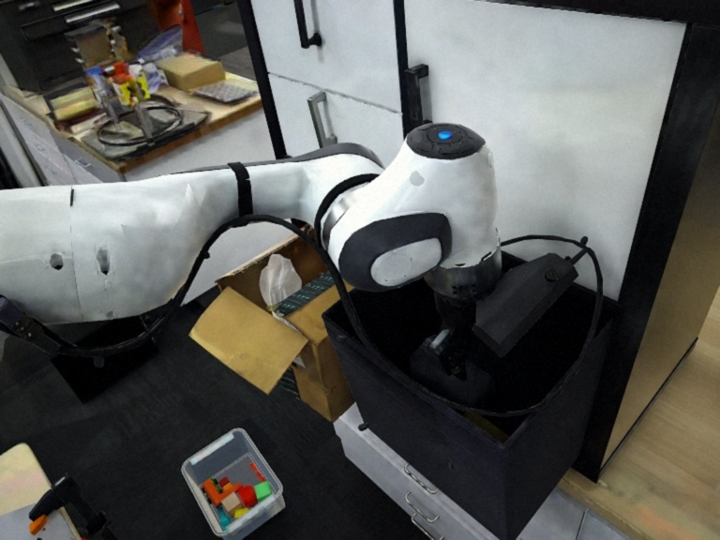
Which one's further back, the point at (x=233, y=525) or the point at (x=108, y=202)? The point at (x=233, y=525) is further away.
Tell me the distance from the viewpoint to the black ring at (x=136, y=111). The black ring at (x=136, y=111) sits about 203.0 centimeters away.
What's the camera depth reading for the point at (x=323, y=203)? It's 52.4 centimeters away.
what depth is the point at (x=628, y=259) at 63.3 centimeters from the camera.
